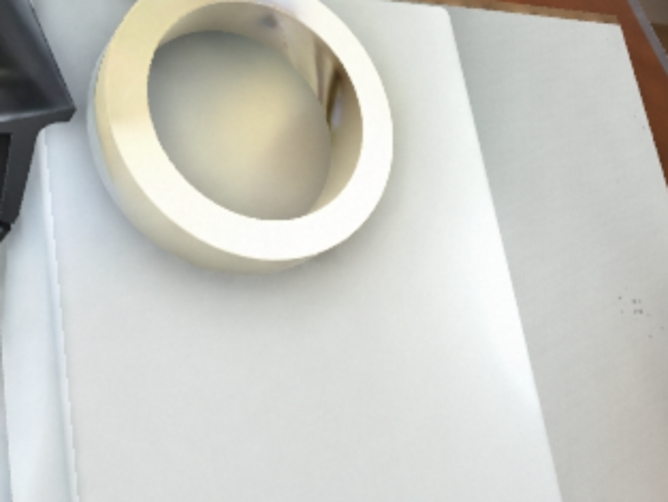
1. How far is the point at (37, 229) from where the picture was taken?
270mm
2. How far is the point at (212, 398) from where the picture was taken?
270mm
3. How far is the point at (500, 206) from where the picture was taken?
506mm
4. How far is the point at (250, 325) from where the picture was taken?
282mm
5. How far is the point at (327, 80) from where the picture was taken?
308mm
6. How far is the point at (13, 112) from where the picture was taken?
257mm
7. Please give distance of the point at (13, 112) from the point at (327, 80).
110mm
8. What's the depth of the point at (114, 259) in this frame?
264mm
